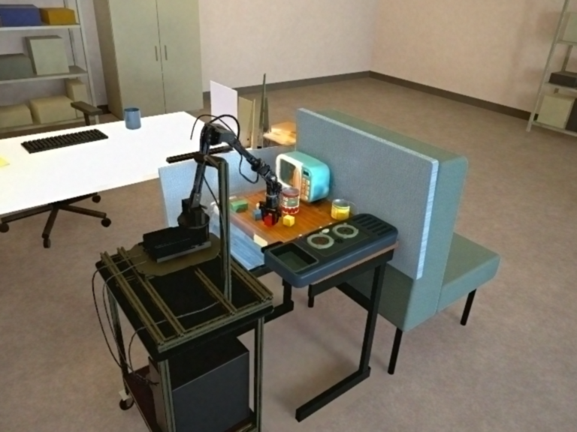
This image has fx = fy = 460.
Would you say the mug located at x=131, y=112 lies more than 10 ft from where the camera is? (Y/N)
N
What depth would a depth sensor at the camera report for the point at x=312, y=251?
4.7 ft
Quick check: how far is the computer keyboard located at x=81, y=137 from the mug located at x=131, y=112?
0.9 ft
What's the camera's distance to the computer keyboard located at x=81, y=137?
7.3 ft
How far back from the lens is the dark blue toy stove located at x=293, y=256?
4.8 ft
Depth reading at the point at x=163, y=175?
5.9 ft
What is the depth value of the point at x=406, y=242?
5.2 ft
